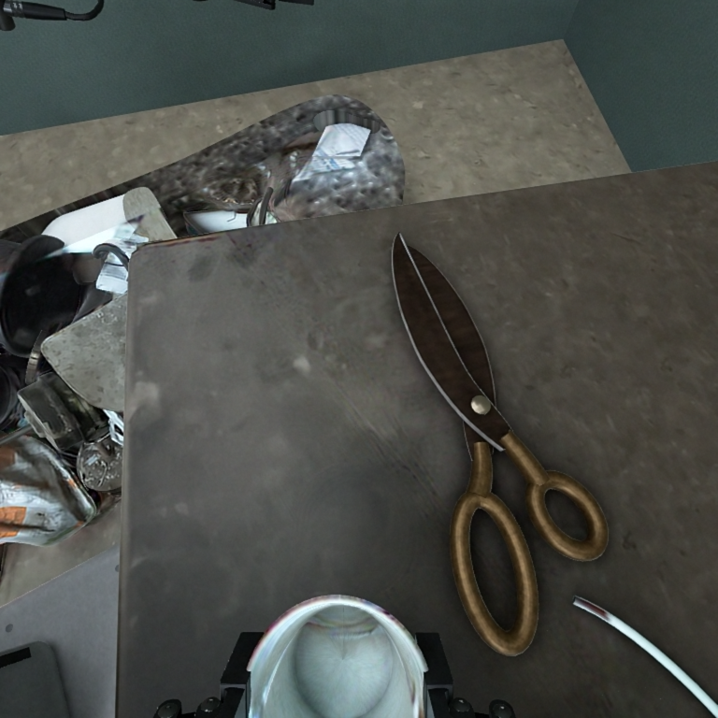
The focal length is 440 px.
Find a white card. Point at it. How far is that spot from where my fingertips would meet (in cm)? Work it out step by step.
Where the fingertips would meet: at (339, 667), depth ≈ 13.5 cm
White card: at (349, 140), depth ≈ 106.3 cm
Forward = object depth − fingertip depth = 106.3 − 13.5 = 92.8 cm
Right of the fingertips ≈ -1.8 cm
Down from the fingertips ≈ -62.3 cm
Straight-line distance = √(forward² + right² + down²) = √(92.8² + (-1.8)² + (-62.3)²) = 111.8 cm
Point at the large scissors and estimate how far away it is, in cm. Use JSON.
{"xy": [437, 350], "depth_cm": 29.6}
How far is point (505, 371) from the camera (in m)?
0.305
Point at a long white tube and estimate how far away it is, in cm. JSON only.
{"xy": [587, 606], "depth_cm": 24.5}
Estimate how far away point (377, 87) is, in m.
1.520
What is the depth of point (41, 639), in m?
0.720
